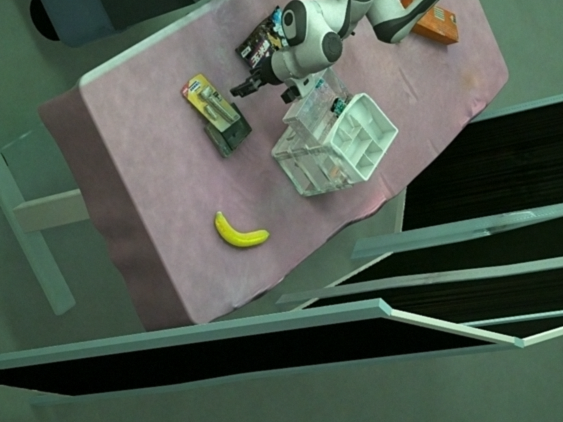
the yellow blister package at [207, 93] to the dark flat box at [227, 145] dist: 0.15 metres
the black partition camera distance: 5.32 metres
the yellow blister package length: 0.16 metres
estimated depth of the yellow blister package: 4.38 metres
